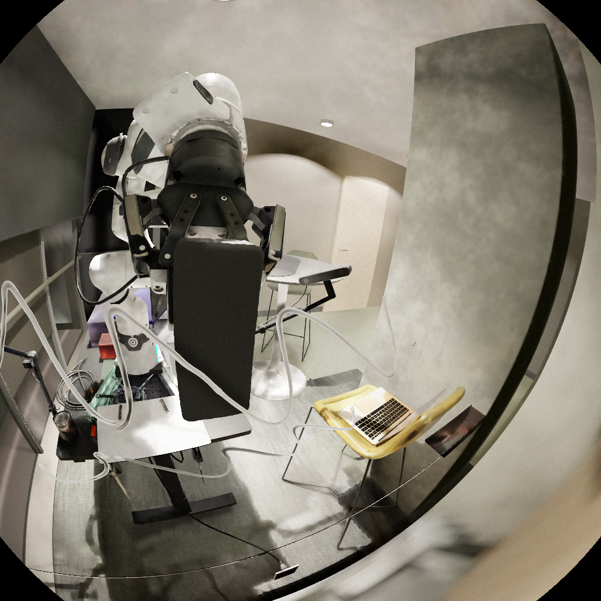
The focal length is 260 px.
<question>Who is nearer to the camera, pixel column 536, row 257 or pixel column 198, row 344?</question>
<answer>Pixel column 198, row 344.</answer>
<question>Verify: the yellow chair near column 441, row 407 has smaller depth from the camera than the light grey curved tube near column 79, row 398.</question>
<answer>No.</answer>
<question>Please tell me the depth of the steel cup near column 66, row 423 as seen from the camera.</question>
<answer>44.4 cm.</answer>
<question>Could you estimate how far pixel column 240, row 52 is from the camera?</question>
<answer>114.1 cm.</answer>
